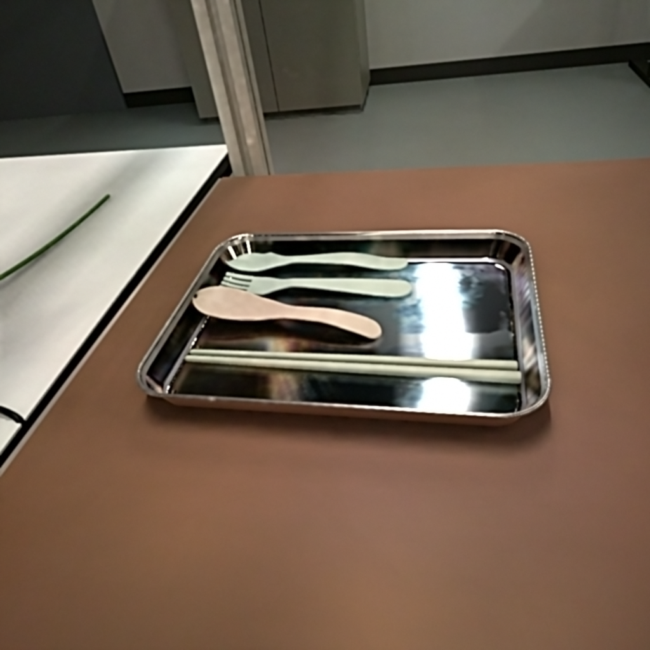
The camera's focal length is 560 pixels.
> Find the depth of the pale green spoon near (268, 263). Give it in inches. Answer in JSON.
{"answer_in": 19.0}
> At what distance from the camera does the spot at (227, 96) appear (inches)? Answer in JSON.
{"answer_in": 24.6}
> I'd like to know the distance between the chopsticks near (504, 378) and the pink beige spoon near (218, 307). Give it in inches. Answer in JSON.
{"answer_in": 8.5}
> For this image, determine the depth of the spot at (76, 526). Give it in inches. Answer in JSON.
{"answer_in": 12.0}
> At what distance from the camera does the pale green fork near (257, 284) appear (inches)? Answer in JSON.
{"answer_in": 18.1}
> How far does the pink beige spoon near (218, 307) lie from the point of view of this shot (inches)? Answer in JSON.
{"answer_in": 17.0}
